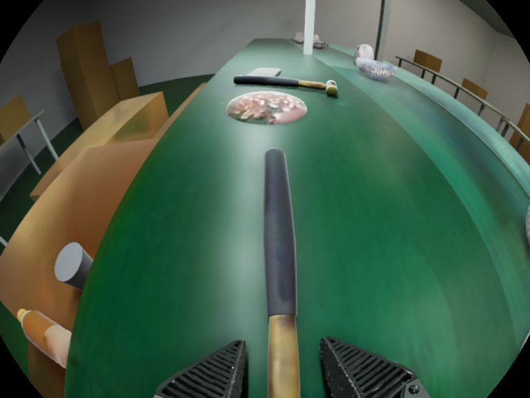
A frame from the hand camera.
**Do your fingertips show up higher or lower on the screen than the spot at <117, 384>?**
The fingertips are higher in the image.

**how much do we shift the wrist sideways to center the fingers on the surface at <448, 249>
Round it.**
Roughly 16 cm right.

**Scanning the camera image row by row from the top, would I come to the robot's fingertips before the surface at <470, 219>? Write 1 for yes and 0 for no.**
0.

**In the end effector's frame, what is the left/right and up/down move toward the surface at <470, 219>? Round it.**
Move the gripper 23 cm right and 5 cm up.

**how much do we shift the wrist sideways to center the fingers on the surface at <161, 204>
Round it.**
Roughly 10 cm left.

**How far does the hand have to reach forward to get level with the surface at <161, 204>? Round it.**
8 cm along the approach axis.

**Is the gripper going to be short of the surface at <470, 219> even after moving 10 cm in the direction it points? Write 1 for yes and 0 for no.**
0

